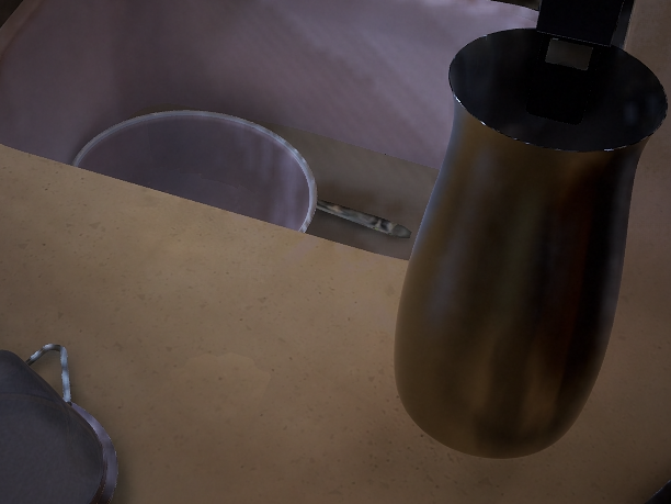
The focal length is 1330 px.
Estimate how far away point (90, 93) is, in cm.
97.7
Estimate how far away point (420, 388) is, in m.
0.534
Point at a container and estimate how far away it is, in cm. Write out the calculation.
Position in the image: (505, 169)
Opposite edges: (421, 223), (622, 267)
Size in the image = sqrt((622 - 421)^2 + (267 - 223)^2) = 206 px
Actual size ≈ 7.7 cm
Distance = focal length * actual size / size in the image = 1330 * 7.7 / 206 = 49.7 cm
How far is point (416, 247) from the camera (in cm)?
52.0
